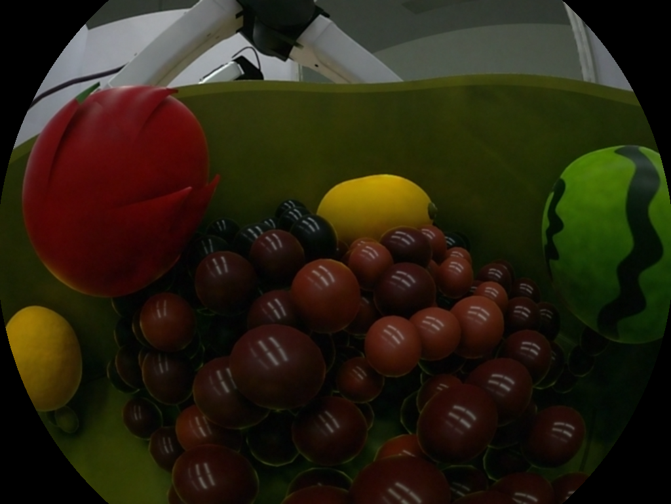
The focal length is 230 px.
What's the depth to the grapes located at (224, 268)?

6.5 cm.

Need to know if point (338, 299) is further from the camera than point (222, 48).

Nope.

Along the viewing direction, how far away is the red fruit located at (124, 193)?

4.4 cm.

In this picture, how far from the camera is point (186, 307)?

6.8 cm.

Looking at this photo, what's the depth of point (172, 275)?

9.9 cm.

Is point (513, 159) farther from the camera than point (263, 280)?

Yep.

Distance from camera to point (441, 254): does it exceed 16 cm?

Nope.

